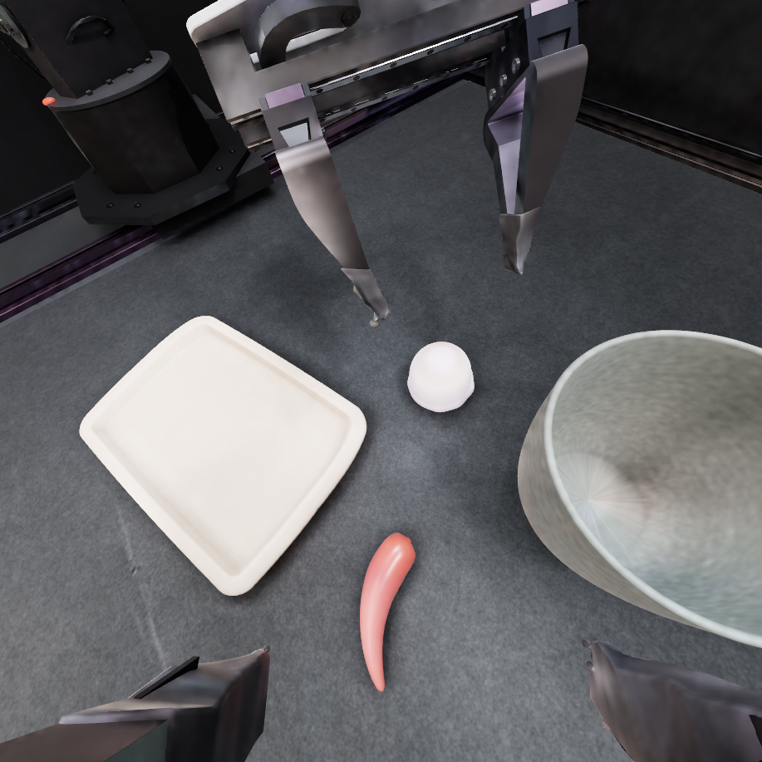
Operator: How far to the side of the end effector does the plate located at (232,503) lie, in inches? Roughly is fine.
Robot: Left by 4in
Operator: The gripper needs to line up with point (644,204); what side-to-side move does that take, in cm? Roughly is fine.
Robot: Right by 24cm
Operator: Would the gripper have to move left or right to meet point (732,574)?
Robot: Right
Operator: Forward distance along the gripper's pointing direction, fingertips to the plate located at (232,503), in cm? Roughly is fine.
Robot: Roughly 16cm
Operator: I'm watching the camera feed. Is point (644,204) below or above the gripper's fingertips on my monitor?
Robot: Above
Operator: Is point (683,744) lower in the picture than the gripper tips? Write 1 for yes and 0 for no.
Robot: 1
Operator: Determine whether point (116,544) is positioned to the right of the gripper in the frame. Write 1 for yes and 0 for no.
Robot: 0
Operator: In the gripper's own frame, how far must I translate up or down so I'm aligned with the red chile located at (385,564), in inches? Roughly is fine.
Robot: Down by 1in
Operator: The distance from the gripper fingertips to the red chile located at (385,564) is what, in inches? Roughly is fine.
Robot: Roughly 5in
